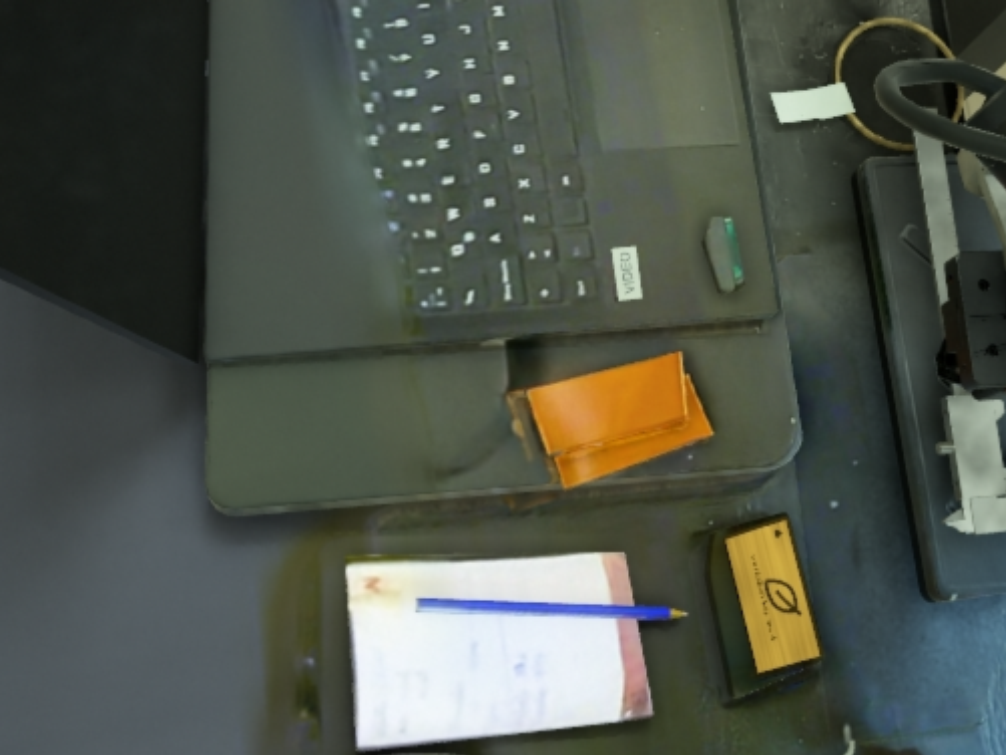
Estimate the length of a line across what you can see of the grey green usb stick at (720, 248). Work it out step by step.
Real size ≈ 4.1 cm
Edge pixels: (713, 217), (732, 292)
Apparent size = √((732 - 713)² + (292 - 217)²) = 77 px
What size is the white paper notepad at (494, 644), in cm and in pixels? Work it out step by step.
Real size ≈ 14.1 cm
Edge pixels: (351, 653), (638, 635)
Apparent size = √((638 - 351)² + (653 - 635)²) = 288 px
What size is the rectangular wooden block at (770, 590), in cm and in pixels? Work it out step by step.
Real size ≈ 7.4 cm
Edge pixels: (755, 526), (789, 664)
Apparent size = √((789 - 755)² + (664 - 526)²) = 142 px
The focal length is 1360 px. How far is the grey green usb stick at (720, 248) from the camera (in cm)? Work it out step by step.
Distance = focal length × real size / apparent size = 1360 × 4.1 / 77 = 72.4 cm
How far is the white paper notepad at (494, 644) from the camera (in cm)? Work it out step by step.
Distance = focal length × real size / apparent size = 1360 × 14.1 / 288 = 66.6 cm
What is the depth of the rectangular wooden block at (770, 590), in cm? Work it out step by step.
Distance = focal length × real size / apparent size = 1360 × 7.4 / 142 = 70.9 cm
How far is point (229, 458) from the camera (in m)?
0.634
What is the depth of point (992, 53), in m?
1.068
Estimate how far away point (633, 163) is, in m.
0.707
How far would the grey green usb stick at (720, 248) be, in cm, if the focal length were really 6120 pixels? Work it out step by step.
Distance = focal length × real size / apparent size = 6120 × 4.1 / 77 = 325.9 cm
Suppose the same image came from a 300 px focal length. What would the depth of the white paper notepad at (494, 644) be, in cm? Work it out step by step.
Distance = focal length × real size / apparent size = 300 × 14.1 / 288 = 14.7 cm
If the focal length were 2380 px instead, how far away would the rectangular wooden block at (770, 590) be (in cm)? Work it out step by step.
Distance = focal length × real size / apparent size = 2380 × 7.4 / 142 = 124.0 cm
